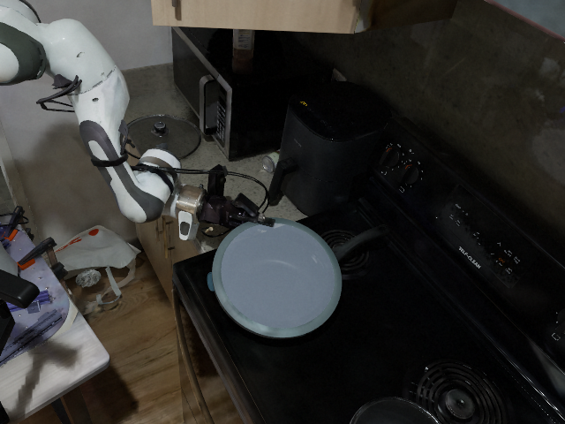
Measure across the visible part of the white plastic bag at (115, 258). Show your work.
True size ~ 26.5 cm
Edges: (76, 276), (137, 249)
Size in the image = sqrt((137 - 76)**2 + (276 - 249)**2) = 67 px
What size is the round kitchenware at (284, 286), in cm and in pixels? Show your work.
True size ~ 28.9 cm
Edges: (230, 231), (322, 324)
Size in the image = sqrt((322 - 230)**2 + (324 - 231)**2) = 131 px
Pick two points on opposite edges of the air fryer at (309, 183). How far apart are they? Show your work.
True size ~ 22.4 cm
Edges: (274, 171), (348, 198)
Size in the image = sqrt((348 - 274)**2 + (198 - 171)**2) = 79 px
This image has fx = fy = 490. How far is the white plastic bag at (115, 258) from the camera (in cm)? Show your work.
Distance = focal length * true size / size in the image = 490 * 26.5 / 67 = 193.8 cm
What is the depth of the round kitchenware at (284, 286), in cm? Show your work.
Distance = focal length * true size / size in the image = 490 * 28.9 / 131 = 108.1 cm
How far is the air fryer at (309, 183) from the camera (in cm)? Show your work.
Distance = focal length * true size / size in the image = 490 * 22.4 / 79 = 138.9 cm
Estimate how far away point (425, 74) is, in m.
1.242
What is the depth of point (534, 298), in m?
0.984
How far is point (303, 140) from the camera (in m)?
1.309
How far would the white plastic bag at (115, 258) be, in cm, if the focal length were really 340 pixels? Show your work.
Distance = focal length * true size / size in the image = 340 * 26.5 / 67 = 134.5 cm
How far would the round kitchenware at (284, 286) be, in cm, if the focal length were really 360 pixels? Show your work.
Distance = focal length * true size / size in the image = 360 * 28.9 / 131 = 79.4 cm
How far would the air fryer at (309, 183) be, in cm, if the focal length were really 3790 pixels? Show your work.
Distance = focal length * true size / size in the image = 3790 * 22.4 / 79 = 1074.6 cm
